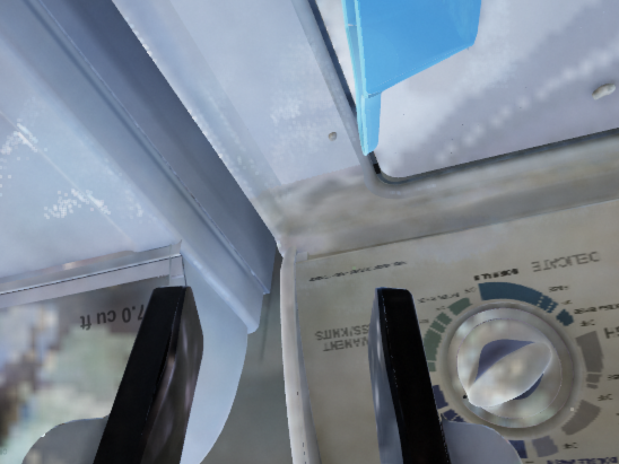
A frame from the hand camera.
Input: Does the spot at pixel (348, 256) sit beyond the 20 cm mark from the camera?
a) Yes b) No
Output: a
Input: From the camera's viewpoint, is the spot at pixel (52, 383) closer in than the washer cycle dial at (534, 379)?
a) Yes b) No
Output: b
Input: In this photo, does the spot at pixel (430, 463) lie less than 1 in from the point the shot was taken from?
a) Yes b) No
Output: b
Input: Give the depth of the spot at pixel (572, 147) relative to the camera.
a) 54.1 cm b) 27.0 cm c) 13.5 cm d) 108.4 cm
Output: b
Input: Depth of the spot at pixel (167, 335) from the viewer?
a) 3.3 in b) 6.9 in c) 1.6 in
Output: a
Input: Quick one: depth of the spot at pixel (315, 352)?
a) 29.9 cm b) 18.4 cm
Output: a
